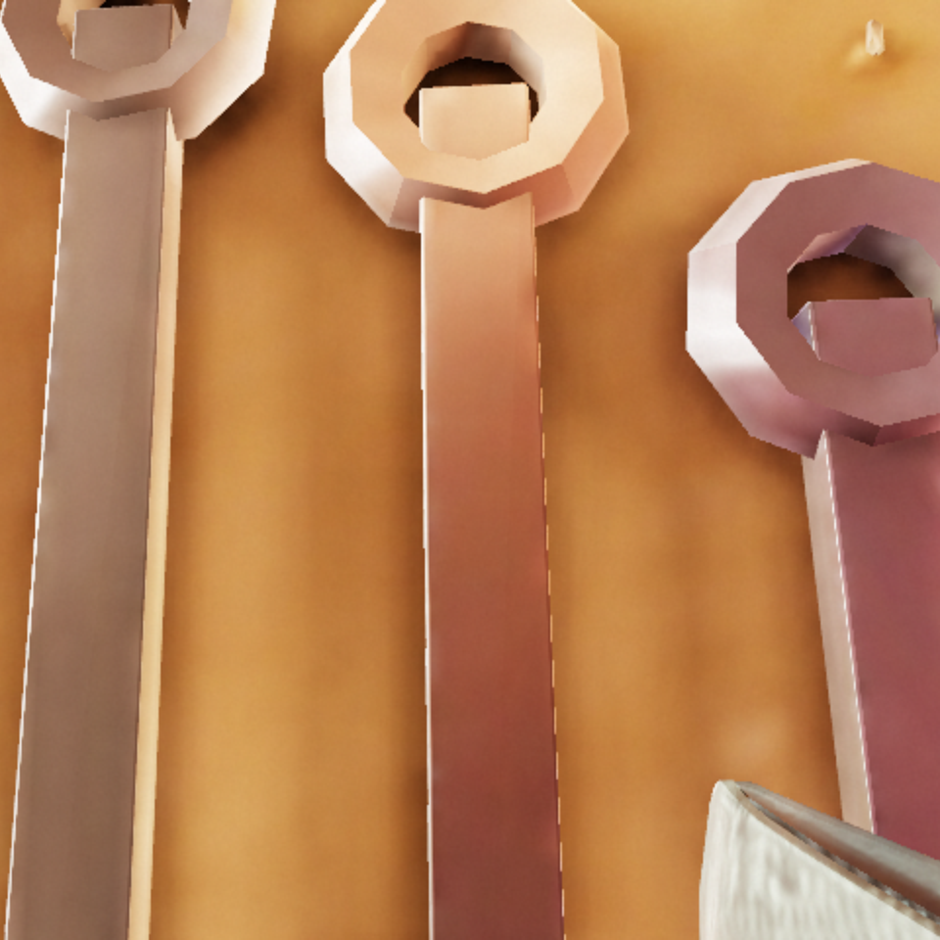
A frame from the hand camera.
**Question:** Report the distance the spanner @ (880,402) lies ahead of the fingertips along the gripper's heading. Round it.
**Answer:** 5 inches.

**Question:** In the gripper's frame of reference, is the surface at (359,112) up or down from the jaws' axis, and how much? Round it.
**Answer:** 3 inches up.

**Question:** Say whether the surface at (512,801) is less than 9.8 inches from the pincer tips. Return a boolean.
**Answer:** True

**Question:** How much do the fingers need to go left or right to get in line with the spanner @ (880,402)? Round it.
**Answer:** 4 inches right.

**Question:** Could you estimate how far the surface at (93,265) is from the fingertips of the gripper? Round it.
**Answer:** 7 inches.

